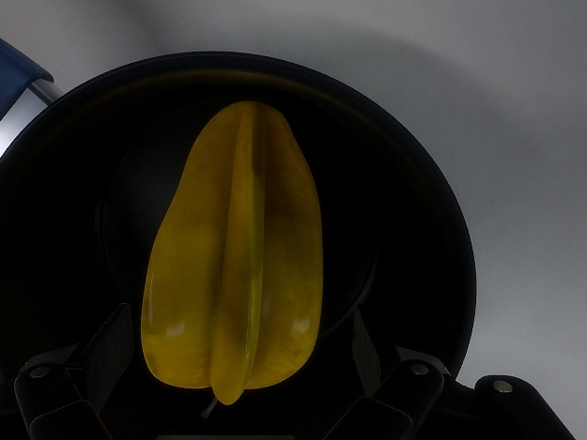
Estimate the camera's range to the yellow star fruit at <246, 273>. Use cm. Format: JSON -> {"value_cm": 15.5}
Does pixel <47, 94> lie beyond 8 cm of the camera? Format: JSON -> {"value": true}
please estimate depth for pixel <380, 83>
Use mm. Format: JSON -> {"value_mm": 211}
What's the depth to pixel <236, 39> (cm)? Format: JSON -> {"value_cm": 20.2}
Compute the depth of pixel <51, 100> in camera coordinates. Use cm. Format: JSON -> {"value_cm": 13.4}
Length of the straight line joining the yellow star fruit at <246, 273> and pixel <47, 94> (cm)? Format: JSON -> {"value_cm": 8.8}
